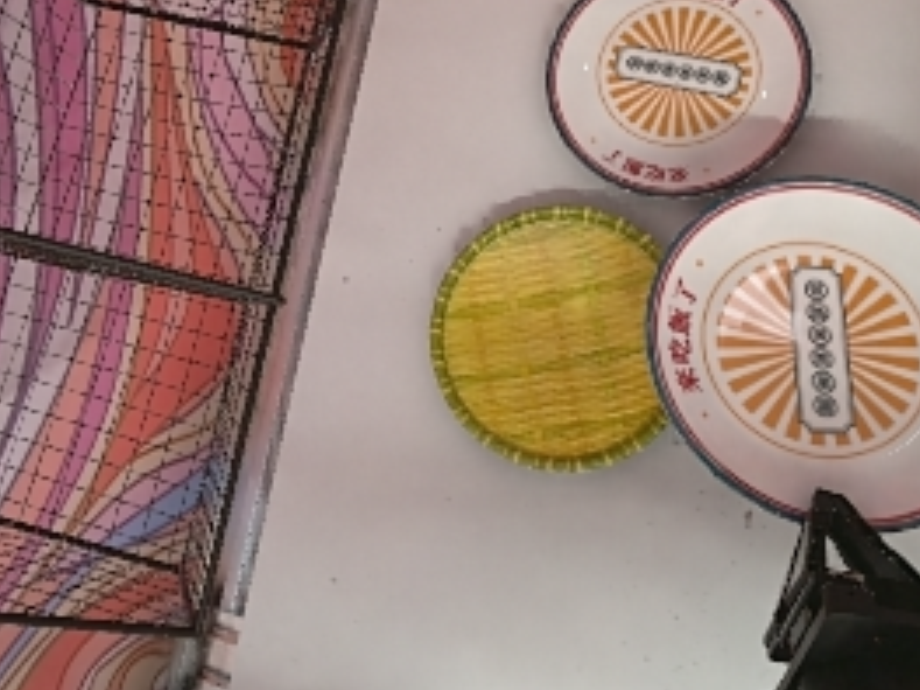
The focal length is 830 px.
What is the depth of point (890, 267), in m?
0.48
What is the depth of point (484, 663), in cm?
54.7
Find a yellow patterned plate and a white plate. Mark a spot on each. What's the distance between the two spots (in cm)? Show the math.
Yellow patterned plate: pixel (547, 390), depth ≈ 56.5 cm
White plate: pixel (774, 306), depth ≈ 47.8 cm
Offset across the image ≈ 13.6 cm
Depth offset = 56.5 - 47.8 = 8.7 cm
Total distance = √(offset across the image² + depth offset²) = √(13.6² + 8.7²) = 16.1 cm
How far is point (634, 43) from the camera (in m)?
0.60
